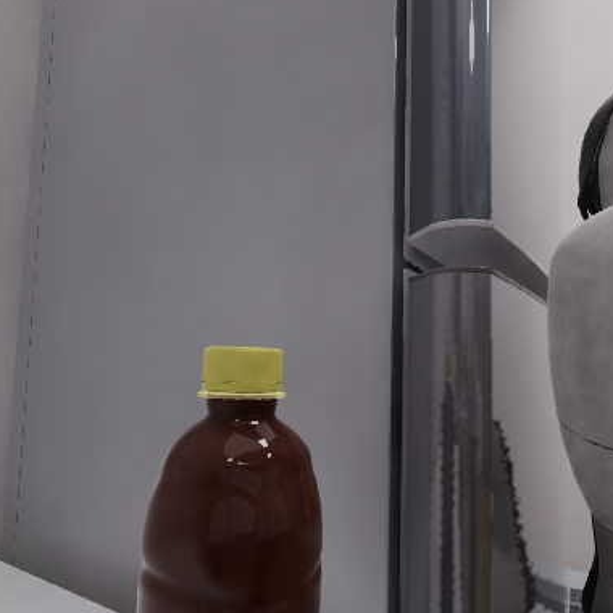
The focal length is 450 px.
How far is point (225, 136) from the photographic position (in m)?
0.429

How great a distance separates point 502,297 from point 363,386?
0.112m

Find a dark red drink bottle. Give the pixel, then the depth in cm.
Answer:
(202, 586), 13.6 cm

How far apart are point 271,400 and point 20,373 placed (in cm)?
53.8

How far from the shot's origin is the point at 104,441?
480mm

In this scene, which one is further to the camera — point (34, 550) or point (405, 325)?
point (34, 550)

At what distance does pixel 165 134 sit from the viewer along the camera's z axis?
479 mm

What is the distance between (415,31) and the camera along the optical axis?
0.324 metres

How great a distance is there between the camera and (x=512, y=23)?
1.072 feet

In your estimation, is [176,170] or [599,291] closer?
[599,291]

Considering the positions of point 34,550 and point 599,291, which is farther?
point 34,550

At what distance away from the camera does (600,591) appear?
35.2cm

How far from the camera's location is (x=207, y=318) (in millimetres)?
415

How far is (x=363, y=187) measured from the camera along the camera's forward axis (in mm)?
336

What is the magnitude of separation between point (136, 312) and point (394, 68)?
0.325 metres

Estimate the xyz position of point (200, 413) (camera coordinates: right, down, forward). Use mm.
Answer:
(-87, 97, 406)

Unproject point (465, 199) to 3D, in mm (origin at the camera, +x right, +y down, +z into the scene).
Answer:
(100, -64, 270)

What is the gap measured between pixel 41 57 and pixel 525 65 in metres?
0.602
